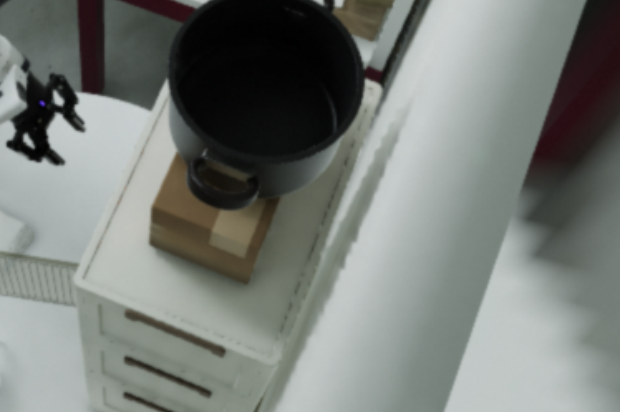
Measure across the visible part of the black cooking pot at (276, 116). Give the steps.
True size ≈ 25.0 cm
Opposite edges: (169, 121), (361, 57)
Apparent size = sqrt((361 - 169)^2 + (121 - 57)^2) = 202 px
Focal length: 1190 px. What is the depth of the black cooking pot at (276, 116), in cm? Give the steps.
Depth = focal length * true size / apparent size = 1190 * 25.0 / 202 = 147.3 cm
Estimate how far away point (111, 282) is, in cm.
163.7
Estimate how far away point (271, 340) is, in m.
1.618
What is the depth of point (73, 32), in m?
3.562
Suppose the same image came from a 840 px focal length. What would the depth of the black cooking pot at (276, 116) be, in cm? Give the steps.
Depth = focal length * true size / apparent size = 840 * 25.0 / 202 = 104.0 cm
